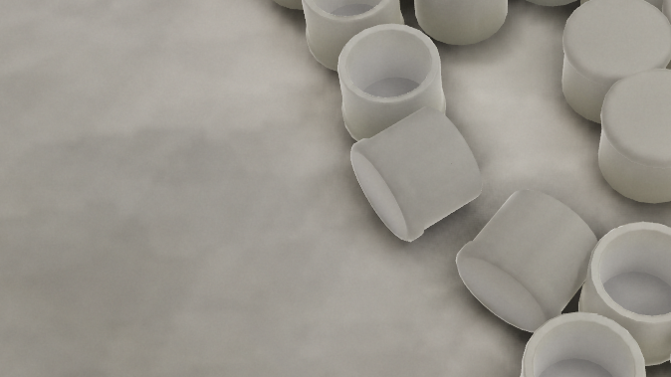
**What's the camera's distance to the small white cylinder at (592, 67)? Reply in plain English.**
In this image, the depth of the small white cylinder at (592, 67) is roughly 215 mm.

**Tell me the distance from the camera to pixel (472, 124). Reply in plain English.**
The camera's distance to pixel (472, 124) comes out to 232 mm.

**what is distance between the small white cylinder at (592, 67) and pixel (145, 293)
Reply in plain English.**
Going straight from the small white cylinder at (592, 67) to pixel (145, 293) covers 93 mm.

